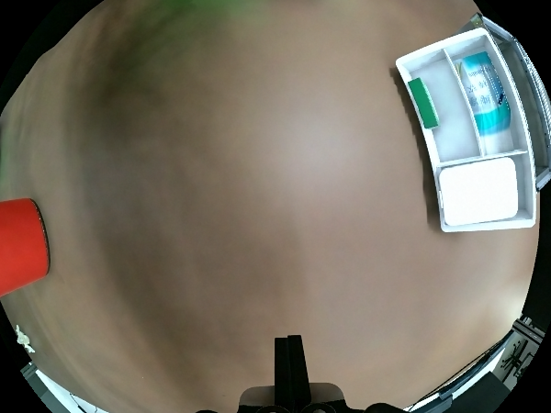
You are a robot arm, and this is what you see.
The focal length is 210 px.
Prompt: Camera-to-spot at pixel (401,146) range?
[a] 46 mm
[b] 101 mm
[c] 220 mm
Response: c

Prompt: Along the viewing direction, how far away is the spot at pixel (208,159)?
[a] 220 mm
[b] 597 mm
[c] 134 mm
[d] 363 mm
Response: a

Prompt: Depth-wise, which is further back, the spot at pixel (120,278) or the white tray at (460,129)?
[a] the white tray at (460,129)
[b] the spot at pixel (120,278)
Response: b

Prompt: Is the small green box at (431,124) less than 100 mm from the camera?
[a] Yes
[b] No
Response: b

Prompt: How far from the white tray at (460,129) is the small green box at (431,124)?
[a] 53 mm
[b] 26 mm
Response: a

